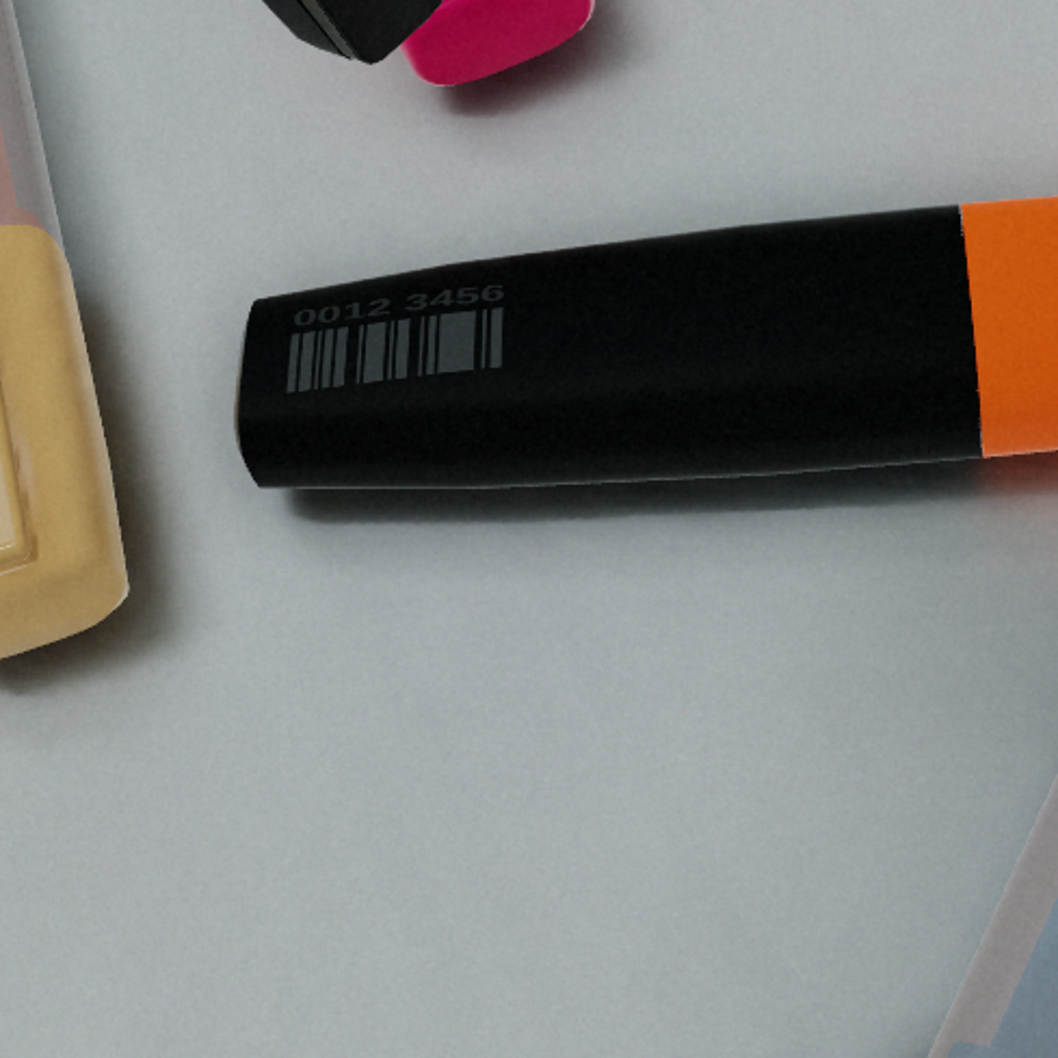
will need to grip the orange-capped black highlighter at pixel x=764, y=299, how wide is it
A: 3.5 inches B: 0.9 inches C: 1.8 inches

B: 0.9 inches

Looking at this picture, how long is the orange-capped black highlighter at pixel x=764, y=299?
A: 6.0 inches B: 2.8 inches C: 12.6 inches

B: 2.8 inches

